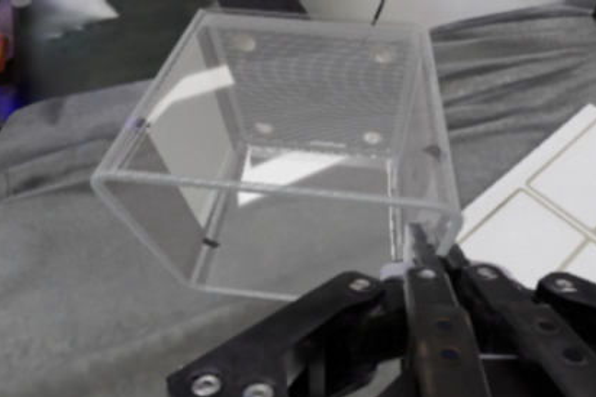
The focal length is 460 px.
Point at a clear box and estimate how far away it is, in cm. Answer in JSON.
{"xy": [271, 210], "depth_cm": 21.7}
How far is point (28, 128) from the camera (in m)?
0.300
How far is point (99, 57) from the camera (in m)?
0.361
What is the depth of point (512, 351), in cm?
9.4
